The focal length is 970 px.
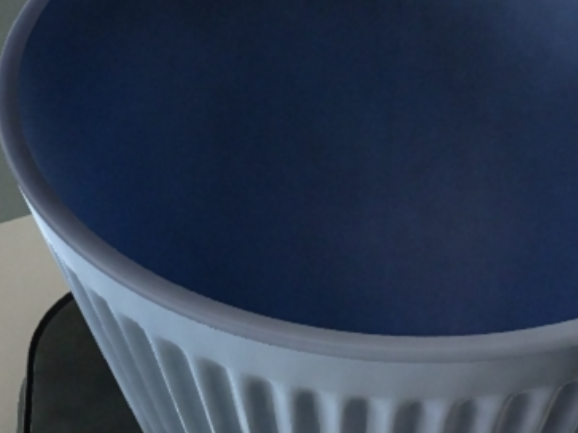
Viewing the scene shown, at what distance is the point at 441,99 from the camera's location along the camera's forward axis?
14.7 cm

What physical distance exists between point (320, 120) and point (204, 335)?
79 millimetres

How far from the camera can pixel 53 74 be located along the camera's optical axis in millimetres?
108

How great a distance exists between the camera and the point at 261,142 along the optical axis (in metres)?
0.148

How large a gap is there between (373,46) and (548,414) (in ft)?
0.242

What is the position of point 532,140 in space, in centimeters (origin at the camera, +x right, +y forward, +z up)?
(3.6, 14.3, 1.1)

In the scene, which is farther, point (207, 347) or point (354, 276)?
point (354, 276)

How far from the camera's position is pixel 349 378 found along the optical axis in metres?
0.074

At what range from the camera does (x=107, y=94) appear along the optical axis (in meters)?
0.121

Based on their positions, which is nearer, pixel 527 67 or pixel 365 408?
pixel 365 408

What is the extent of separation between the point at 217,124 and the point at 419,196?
1.47 inches

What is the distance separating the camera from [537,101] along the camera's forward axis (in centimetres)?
13.9

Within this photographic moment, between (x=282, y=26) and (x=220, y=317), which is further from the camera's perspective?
(x=282, y=26)

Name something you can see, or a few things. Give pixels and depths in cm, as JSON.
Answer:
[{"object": "blue cup", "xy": [351, 123], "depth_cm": 15.1}]

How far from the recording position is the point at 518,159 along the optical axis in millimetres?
146

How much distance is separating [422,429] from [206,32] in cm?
7.0

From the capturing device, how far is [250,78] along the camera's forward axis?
14.1 cm

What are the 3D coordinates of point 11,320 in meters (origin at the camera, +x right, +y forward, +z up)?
(-0.075, 0.262, -0.028)
